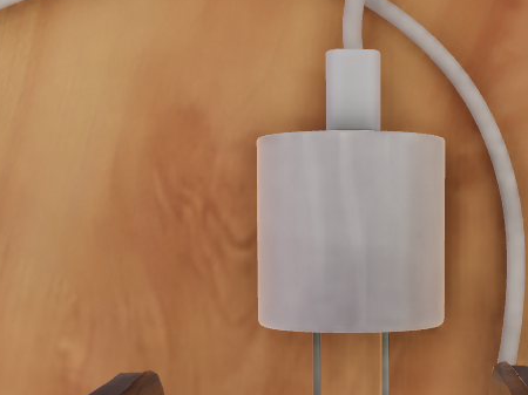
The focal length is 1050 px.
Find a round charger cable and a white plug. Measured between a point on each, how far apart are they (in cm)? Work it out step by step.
Round charger cable: at (512, 331), depth: about 19.8 cm
White plug: at (360, 230), depth: about 17.9 cm
Difference in the image plane: about 3.4 cm
Depth difference = 19.8 - 17.9 = 1.9 cm
Distance = sqrt(difference in the image plane^2 + depth difference^2) = sqrt(3.4^2 + 1.9^2) = 3.9 cm
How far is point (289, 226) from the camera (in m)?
0.182
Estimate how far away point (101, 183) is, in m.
0.230
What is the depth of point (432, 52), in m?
0.206
